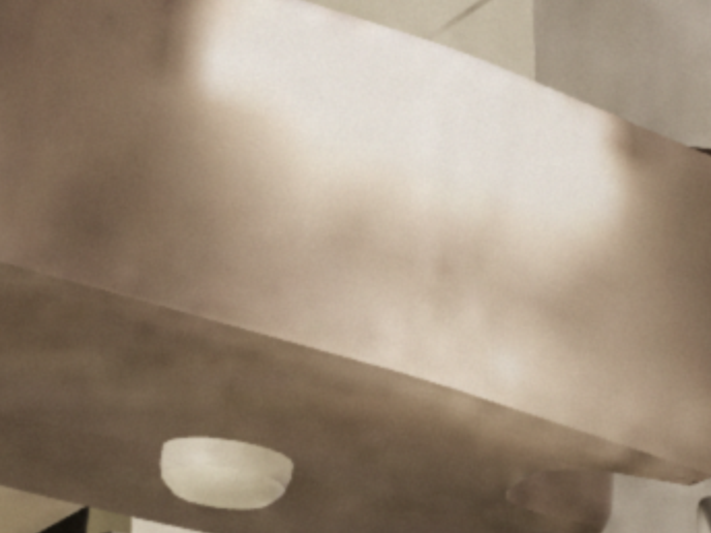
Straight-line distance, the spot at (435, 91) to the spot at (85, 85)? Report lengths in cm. 1.3 centimetres.
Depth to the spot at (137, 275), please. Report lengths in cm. 7.9 centimetres.
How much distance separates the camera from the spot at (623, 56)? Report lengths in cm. 24.2 centimetres.
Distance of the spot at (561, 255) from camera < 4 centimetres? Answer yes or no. No.
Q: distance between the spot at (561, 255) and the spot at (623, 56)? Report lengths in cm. 15.8 centimetres.
